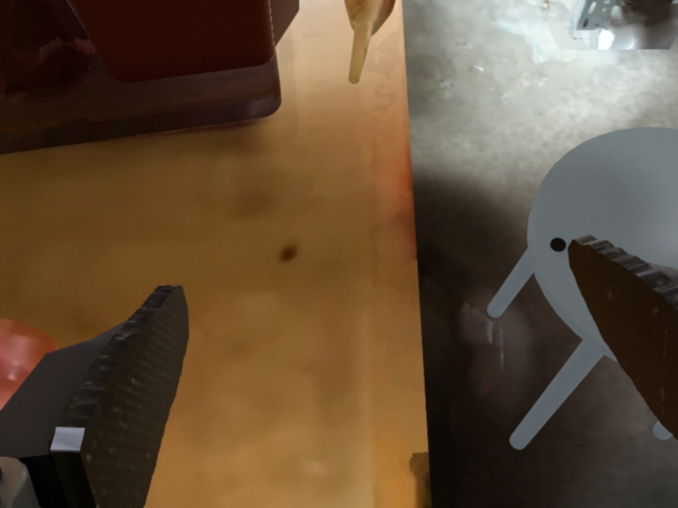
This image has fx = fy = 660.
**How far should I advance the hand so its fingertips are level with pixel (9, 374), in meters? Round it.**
~0.10 m

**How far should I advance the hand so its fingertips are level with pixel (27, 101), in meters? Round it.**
~0.25 m

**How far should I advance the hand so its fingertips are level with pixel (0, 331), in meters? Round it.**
~0.11 m

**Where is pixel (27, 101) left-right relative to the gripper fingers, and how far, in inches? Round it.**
7 in left

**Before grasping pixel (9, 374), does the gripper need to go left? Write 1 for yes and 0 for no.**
1

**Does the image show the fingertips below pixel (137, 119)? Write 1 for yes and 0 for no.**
1

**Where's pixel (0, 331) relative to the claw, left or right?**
left

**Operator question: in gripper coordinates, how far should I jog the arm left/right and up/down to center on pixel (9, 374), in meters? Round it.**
0.13 m left; 0.08 m down

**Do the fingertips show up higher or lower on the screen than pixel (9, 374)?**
higher

